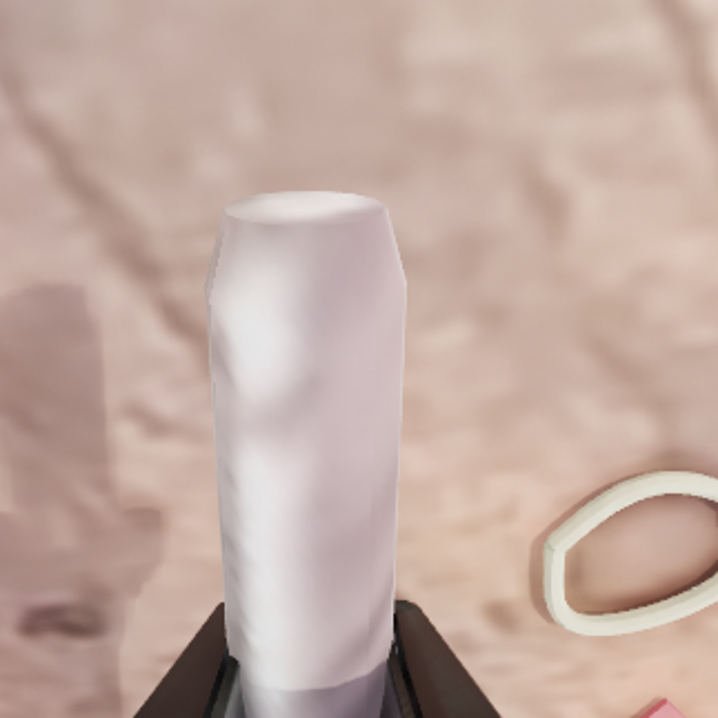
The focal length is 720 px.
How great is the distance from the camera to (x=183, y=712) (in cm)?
6.5

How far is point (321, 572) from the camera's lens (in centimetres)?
6.6

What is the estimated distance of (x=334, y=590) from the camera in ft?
0.219

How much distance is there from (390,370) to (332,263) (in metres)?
0.012

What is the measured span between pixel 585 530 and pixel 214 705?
107 mm

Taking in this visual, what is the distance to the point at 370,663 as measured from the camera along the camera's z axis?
0.073m

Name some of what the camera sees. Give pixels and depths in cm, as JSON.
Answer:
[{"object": "white cable tie", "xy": [627, 490], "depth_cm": 15.2}]

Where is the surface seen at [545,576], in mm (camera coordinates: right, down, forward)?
(40, 47, 161)

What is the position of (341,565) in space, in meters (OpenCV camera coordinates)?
(-0.002, 0.018, 0.066)

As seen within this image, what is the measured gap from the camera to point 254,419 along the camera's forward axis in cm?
6.0

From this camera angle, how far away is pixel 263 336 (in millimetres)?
57

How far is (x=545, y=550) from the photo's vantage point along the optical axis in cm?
15.9

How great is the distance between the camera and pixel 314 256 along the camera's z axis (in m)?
0.055

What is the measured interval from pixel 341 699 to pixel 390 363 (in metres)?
0.035
